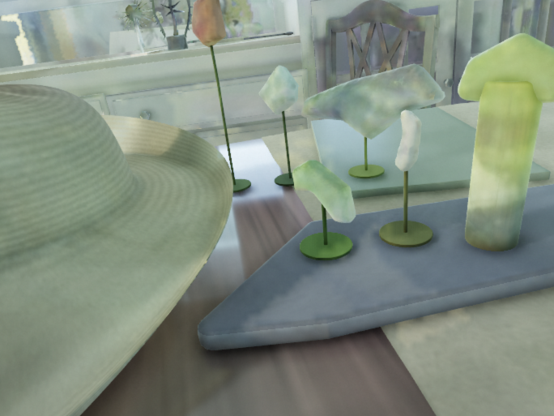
[request] Report the depth value at pixel column 16, row 289.
[reply] roughly 17.6 cm
[request] Measure the straight-line distance from the olive-green disc located at column 394, row 231 to the green stand ornament located at column 340, row 245.
[reply] roughly 3.7 cm
[request] What's farther from the viewpoint: the olive-green disc located at column 394, row 231 or the chair located at column 385, row 14?
[reply] the chair
[request] Say the depth of the green stand ornament located at column 340, row 245.
[reply] roughly 24.9 cm
[request] The pale green ornament located at column 278, row 82 closer than 70 cm to the lens?
[reply] yes
[request] Is the separation between the peach flower located at column 209, row 31 and the camera under 80 cm?
[reply] yes
[request] Tell me the distance from the camera to pixel column 83, row 305.
[reply] roughly 17.9 cm
[request] Work out how far pixel column 10, row 319 is from the camera's viewpoint.
[reply] roughly 16.8 cm
